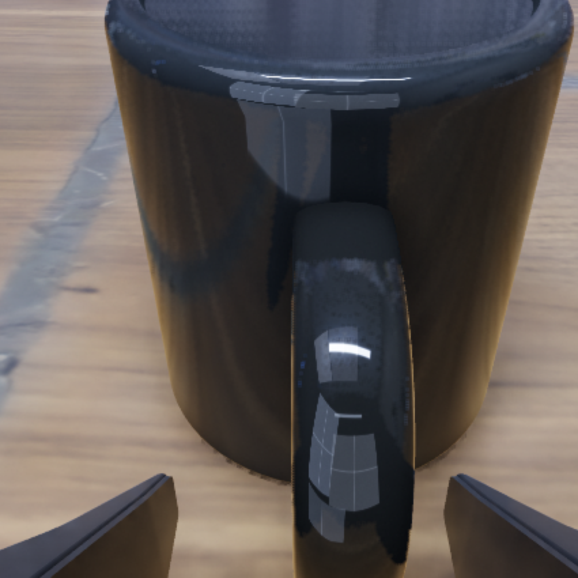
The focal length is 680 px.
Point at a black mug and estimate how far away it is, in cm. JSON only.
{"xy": [378, 218], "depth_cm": 10.9}
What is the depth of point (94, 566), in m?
0.08
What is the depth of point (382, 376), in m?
0.09
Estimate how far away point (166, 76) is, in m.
0.11
